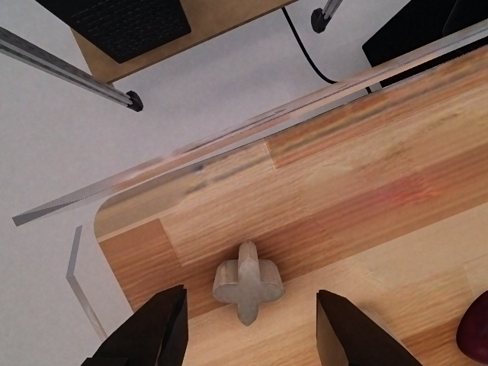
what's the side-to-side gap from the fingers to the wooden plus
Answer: 0.005 meters right.
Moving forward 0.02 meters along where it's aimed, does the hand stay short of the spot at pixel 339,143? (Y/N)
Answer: Y.
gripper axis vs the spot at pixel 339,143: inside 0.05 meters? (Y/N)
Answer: N.
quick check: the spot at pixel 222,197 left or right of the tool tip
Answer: Left.
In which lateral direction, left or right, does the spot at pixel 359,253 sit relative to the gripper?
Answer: Right.
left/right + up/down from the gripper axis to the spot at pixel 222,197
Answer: 0.015 meters left, then 0.041 meters up.
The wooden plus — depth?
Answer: 0.106 meters.
